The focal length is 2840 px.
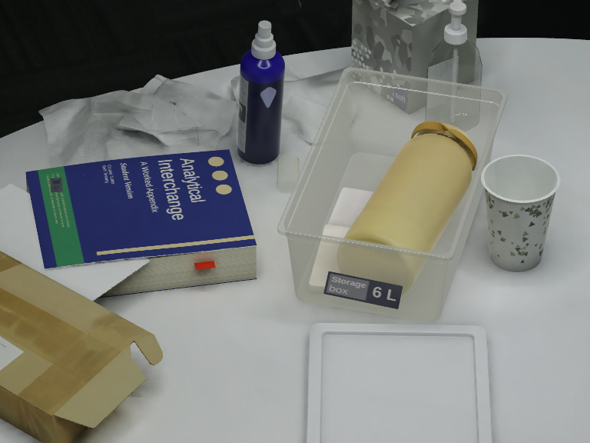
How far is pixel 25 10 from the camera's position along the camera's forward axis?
16.094ft

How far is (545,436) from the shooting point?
298.0 cm

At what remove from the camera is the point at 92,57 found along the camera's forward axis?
4794 millimetres

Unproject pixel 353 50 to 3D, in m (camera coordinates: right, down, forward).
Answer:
(0.072, -0.208, 3.465)

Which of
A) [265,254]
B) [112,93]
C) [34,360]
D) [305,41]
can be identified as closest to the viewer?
[34,360]

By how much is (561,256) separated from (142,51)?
5.628ft

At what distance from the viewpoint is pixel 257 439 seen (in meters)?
2.974

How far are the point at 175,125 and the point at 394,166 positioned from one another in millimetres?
297

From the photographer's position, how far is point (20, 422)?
2975 mm

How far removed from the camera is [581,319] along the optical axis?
3131 mm

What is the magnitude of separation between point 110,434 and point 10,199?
37.1cm

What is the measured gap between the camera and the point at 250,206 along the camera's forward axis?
328.9 centimetres

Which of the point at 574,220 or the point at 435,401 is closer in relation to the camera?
the point at 435,401

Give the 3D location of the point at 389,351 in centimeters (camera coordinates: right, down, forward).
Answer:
(10.2, 14.0, 307.1)

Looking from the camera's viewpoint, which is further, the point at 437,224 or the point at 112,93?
the point at 112,93

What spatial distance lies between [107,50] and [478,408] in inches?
76.80

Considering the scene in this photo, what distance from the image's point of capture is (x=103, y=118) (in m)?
3.386
